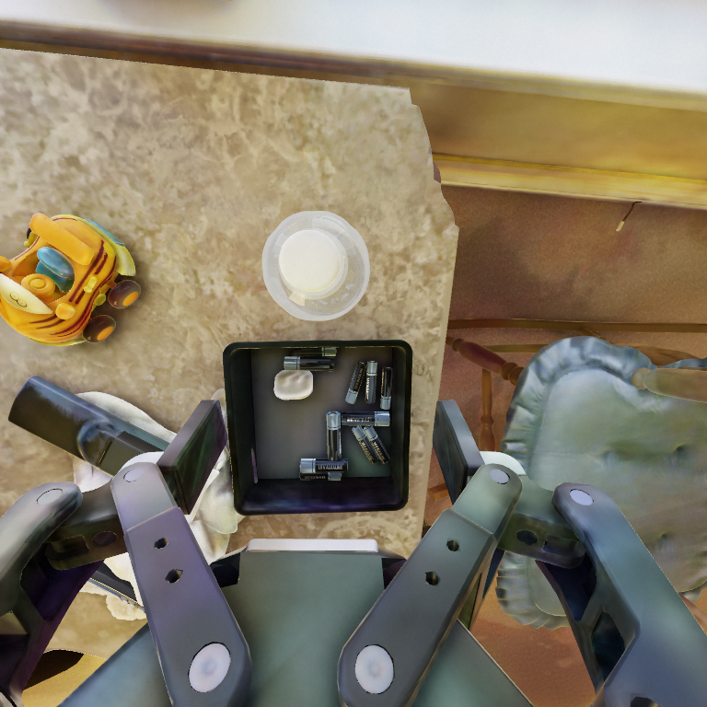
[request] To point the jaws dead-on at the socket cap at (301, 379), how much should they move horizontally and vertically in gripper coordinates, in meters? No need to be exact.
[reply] 0.04m left and 0.09m down.
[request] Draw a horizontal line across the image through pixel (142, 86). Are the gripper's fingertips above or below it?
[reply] Below.
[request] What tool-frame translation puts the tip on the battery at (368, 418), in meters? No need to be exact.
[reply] 0.03m right, 0.13m down and 0.16m forward.
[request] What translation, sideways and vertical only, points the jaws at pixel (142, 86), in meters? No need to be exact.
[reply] 0.18m left and 0.17m up.
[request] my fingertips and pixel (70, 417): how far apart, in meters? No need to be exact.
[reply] 0.33m.
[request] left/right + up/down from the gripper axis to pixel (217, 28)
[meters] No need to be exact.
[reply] 0.13m left and 0.23m up.
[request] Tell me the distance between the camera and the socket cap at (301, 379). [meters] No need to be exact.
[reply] 0.35m.
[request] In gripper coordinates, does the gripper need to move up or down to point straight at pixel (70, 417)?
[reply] Down.
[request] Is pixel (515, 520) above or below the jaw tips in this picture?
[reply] Below.
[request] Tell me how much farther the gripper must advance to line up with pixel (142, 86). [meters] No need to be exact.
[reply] 0.26m.
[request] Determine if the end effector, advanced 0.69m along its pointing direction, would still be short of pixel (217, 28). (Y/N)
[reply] N.
